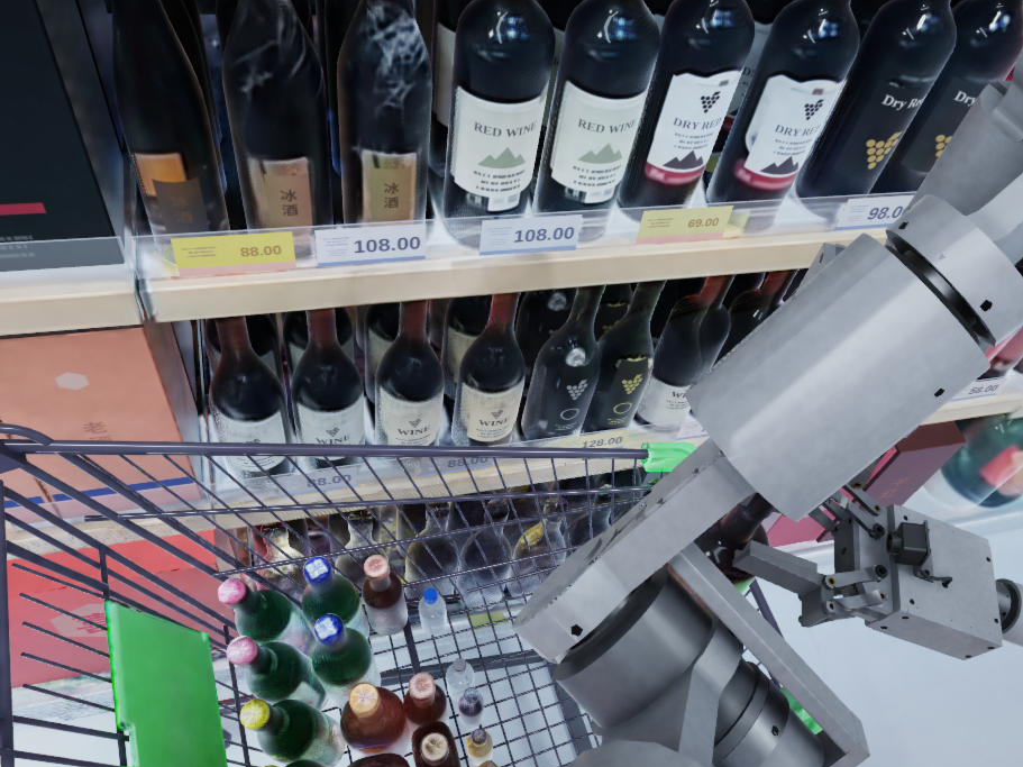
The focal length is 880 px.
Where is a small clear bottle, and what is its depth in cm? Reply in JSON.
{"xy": [430, 611], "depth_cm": 106.0}
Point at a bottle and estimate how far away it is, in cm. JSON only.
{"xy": [786, 99], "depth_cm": 75.8}
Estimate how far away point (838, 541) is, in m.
0.67
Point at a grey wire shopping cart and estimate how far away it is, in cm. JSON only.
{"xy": [184, 754], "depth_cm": 79.7}
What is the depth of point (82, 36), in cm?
66.8
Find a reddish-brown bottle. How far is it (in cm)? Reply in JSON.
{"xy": [386, 618], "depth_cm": 105.5}
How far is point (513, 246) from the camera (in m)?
0.80
